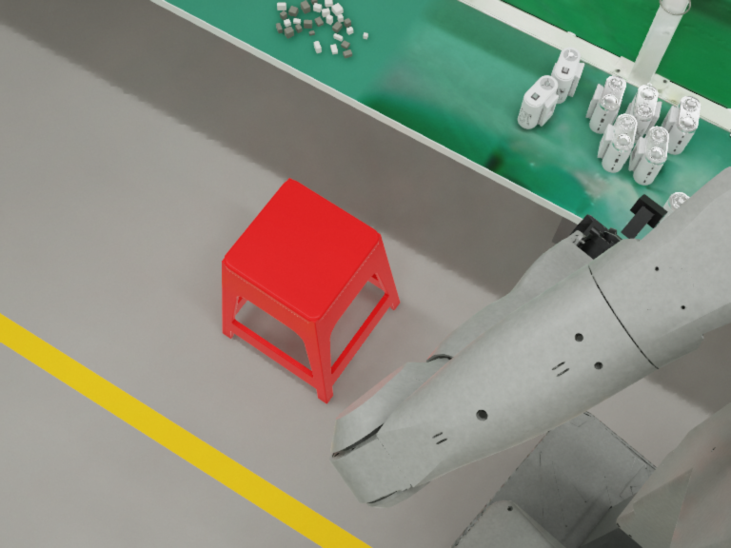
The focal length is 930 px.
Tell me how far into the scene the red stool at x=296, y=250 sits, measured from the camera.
~1.899 m

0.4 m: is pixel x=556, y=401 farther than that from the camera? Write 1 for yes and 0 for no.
1

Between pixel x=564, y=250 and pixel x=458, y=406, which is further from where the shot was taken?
pixel x=564, y=250

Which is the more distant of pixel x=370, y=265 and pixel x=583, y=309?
pixel x=370, y=265

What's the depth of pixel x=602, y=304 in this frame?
~0.803 m

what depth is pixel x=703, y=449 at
~1.129 m

